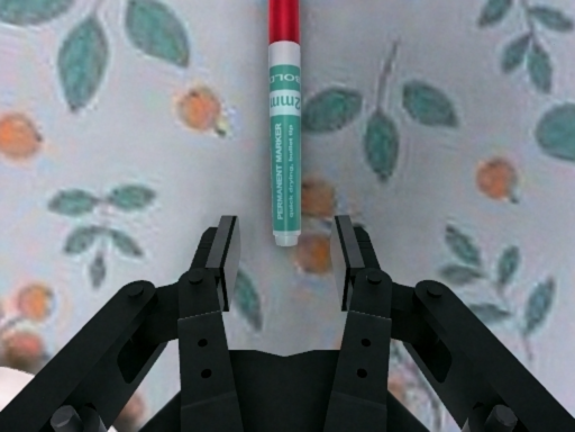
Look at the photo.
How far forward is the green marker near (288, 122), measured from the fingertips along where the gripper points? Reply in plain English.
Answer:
Projected onto the approach axis, the distance from the fingertips to the green marker near (288, 122) comes to 4.7 centimetres.
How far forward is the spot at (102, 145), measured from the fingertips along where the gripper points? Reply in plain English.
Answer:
Projected onto the approach axis, the distance from the fingertips to the spot at (102, 145) comes to 5.6 centimetres.
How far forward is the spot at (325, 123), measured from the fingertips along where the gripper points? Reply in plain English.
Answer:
Projected onto the approach axis, the distance from the fingertips to the spot at (325, 123) comes to 6.2 centimetres.
